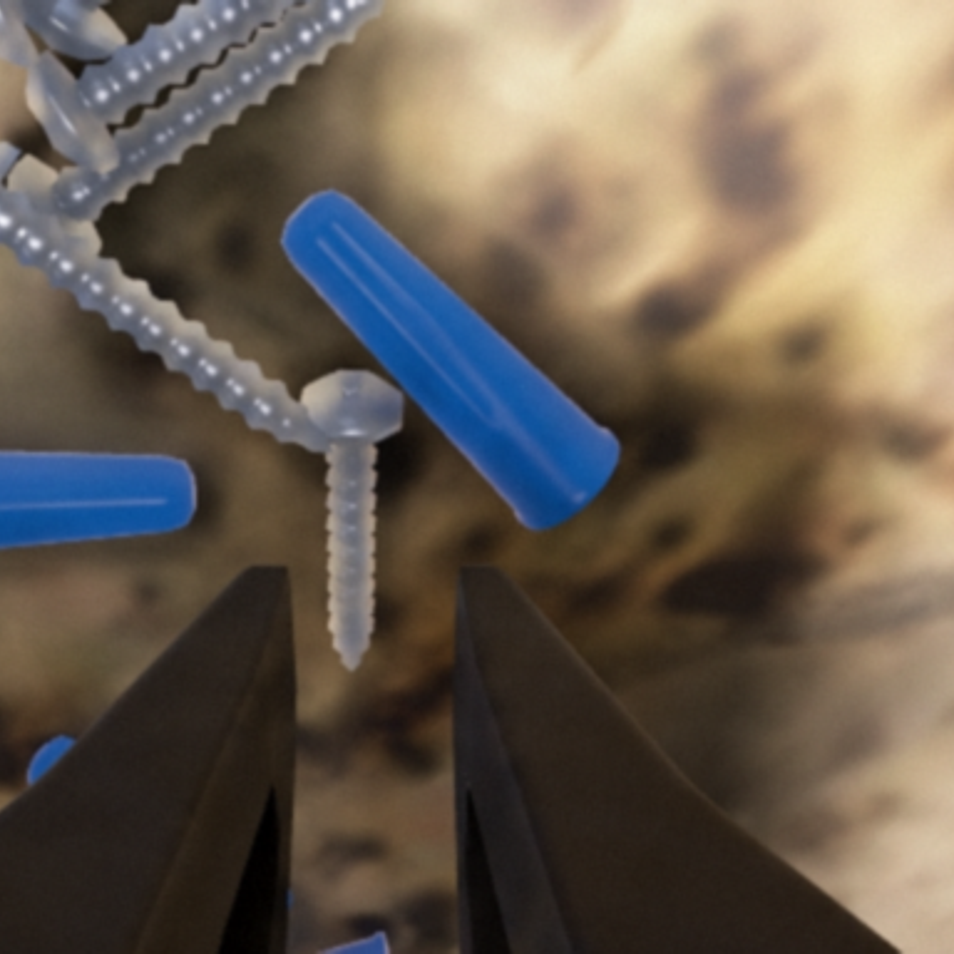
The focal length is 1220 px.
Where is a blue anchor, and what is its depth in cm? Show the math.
Pixel: (366, 284)
Edges: (297, 208), (589, 501)
Size in the image = √((589 − 297)² + (501 − 208)²) = 414 px
Real size ≈ 2.9 cm
Depth = focal length × real size ÷ size in the image = 1220 × 2.9 ÷ 414 = 8.5 cm
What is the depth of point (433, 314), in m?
0.081
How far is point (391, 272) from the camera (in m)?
0.080
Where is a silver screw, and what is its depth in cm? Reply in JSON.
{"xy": [351, 503], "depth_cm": 9.1}
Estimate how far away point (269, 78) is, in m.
0.075
